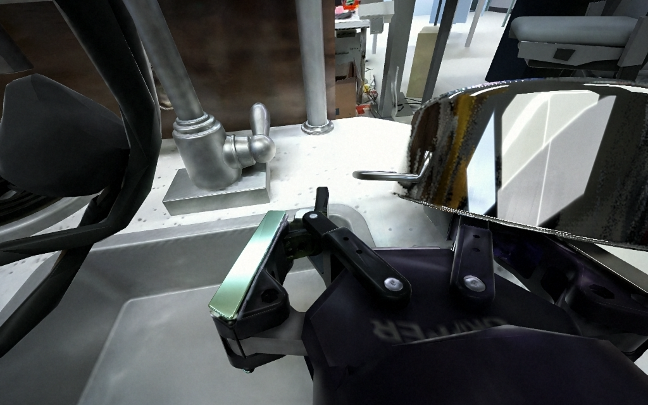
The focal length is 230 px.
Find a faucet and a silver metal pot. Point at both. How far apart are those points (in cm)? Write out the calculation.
Faucet: pixel (212, 178), depth ≈ 19.3 cm
Silver metal pot: pixel (586, 138), depth ≈ 8.2 cm
Gap in the image plane ≈ 18.7 cm
Depth gap = 19.3 − 8.2 = 11.1 cm
Straight-line distance = √(gap in the image plane² + depth gap²) = √(18.7² + 11.1²) = 21.7 cm
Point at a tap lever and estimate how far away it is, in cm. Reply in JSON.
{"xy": [259, 118], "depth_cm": 22.0}
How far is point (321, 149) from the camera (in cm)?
28.2
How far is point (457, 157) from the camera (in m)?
0.105
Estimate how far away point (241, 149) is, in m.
0.194
